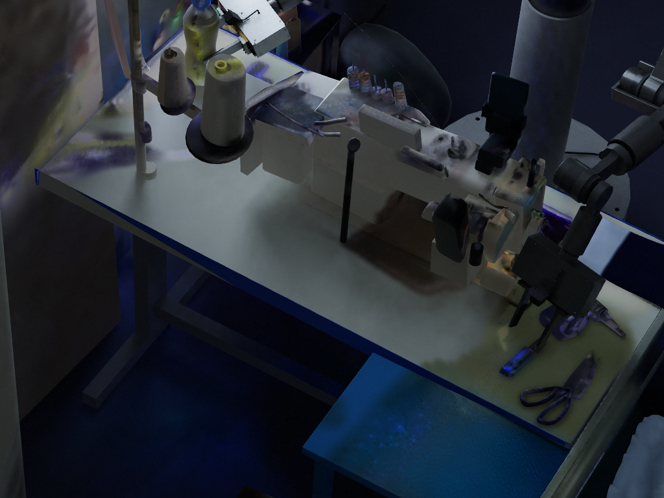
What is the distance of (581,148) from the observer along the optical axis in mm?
5236

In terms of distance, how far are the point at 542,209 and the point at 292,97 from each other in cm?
57.9

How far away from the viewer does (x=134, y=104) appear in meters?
4.280

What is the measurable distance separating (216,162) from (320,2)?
1.101 meters

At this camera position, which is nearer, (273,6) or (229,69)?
(229,69)

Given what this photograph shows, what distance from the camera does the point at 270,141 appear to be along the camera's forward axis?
4.304m

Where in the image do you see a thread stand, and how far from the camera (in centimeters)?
(139, 89), 422.6 centimeters

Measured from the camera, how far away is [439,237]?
400.3cm

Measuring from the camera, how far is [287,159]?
4317mm

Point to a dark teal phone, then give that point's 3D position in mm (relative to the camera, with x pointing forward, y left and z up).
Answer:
(507, 96), at (4092, -338, 293)

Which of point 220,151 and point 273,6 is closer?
point 220,151

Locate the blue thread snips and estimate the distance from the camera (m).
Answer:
(507, 367), 4.129 m

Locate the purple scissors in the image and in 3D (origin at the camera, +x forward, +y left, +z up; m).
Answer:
[577,384], at (4.122, -0.476, -0.264)

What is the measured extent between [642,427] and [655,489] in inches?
6.57

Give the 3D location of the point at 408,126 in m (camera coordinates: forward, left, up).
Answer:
(4.144, -0.150, 0.239)

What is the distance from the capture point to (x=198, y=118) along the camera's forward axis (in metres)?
4.137

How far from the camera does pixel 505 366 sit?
13.554ft

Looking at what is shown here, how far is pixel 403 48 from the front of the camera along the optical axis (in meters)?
5.352

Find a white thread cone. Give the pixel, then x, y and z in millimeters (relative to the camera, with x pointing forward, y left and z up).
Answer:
(229, 90), at (3987, 192, 298)

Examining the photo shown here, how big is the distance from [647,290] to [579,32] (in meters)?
0.704

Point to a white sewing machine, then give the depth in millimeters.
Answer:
[302,114], 4264 millimeters

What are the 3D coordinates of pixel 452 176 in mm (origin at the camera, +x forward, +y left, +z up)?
(4170, -238, 143)

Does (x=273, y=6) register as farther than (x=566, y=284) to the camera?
Yes
